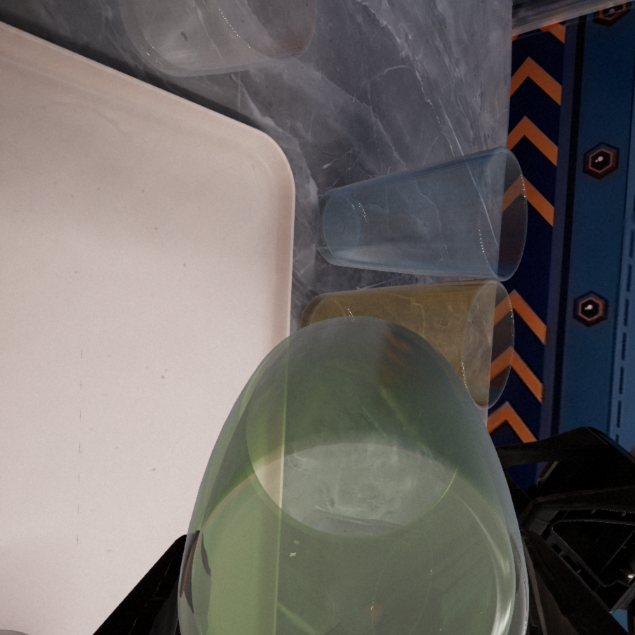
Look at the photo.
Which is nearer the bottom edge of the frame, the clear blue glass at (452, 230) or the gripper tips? the gripper tips
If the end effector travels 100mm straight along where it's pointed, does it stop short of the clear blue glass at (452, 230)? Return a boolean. true
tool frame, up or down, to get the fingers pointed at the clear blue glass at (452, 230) down
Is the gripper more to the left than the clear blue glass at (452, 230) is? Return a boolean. true
